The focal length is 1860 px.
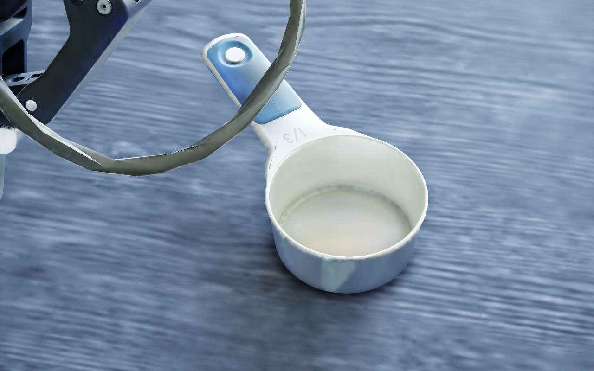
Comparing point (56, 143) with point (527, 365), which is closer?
point (56, 143)

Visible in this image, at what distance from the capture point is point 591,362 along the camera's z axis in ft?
2.415

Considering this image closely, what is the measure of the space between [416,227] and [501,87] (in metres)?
0.116

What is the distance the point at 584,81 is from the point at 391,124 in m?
0.091

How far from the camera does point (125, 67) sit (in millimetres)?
837

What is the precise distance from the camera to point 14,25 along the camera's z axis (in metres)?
0.646

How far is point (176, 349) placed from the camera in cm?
73.9

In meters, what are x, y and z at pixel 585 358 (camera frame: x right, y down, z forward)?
(0.114, 0.069, 0.737)

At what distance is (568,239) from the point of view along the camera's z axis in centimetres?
77.6

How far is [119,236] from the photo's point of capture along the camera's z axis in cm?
77.5

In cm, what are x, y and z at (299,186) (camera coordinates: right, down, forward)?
(0.1, 0.0, 78.2)

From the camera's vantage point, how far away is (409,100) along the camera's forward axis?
0.826m

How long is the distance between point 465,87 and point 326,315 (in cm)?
14.1

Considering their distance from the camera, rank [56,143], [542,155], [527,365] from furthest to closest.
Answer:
[542,155], [527,365], [56,143]

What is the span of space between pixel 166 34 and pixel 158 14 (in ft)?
0.044

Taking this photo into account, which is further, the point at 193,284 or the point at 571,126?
the point at 571,126

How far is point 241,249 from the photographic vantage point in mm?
771
